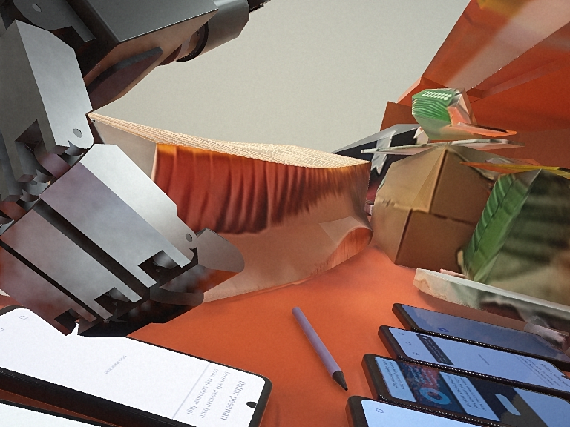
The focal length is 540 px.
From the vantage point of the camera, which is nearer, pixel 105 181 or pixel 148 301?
pixel 105 181

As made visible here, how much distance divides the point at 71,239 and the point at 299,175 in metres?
0.438

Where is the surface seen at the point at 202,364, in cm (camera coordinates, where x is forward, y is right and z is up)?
(31.7, -4.9, -8.9)

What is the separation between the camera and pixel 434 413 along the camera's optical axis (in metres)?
0.331

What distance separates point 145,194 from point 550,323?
539 millimetres

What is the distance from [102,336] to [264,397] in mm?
94

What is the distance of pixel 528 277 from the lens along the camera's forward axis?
2.375 feet

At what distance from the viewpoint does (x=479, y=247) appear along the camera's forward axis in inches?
29.64

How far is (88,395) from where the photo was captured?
25.6 cm

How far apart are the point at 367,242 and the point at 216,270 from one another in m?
0.720

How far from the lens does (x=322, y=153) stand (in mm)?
1020

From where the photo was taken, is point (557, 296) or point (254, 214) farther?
point (557, 296)

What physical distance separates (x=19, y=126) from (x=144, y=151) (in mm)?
290

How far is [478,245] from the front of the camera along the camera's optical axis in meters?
0.767

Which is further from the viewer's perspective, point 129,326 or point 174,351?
point 174,351

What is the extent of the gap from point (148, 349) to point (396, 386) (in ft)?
0.534

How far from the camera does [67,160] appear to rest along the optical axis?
199 millimetres

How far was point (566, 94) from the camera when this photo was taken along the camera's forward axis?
1.026m

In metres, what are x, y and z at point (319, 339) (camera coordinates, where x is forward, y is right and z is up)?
(0.407, 0.026, -0.096)

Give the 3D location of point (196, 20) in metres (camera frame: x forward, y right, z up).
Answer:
(0.311, -0.052, 0.112)

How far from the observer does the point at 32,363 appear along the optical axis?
272mm

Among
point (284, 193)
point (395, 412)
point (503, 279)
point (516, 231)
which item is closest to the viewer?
point (395, 412)

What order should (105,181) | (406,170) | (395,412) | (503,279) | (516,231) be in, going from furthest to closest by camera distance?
1. (406,170)
2. (503,279)
3. (516,231)
4. (395,412)
5. (105,181)
